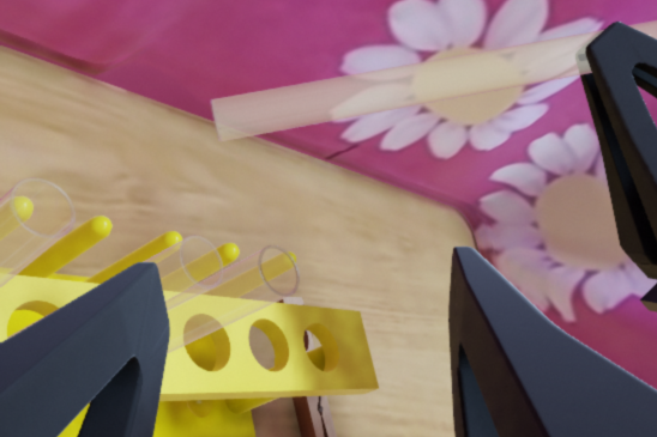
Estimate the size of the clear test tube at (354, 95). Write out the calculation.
Real span ≈ 12.1 cm
Opposite edges: (213, 121), (586, 54)
Span in pixels = sqrt((586 - 213)^2 + (121 - 54)^2) = 379 px
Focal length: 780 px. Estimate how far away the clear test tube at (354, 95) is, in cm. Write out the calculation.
Distance from the camera = focal length * real span / span in pixels = 780 * 12.1 / 379 = 24.9 cm
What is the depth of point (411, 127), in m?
0.549
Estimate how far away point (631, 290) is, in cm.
61.1
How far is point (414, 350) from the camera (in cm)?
56.3
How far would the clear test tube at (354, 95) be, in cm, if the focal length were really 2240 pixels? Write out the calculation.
Distance from the camera = focal length * real span / span in pixels = 2240 * 12.1 / 379 = 71.5 cm
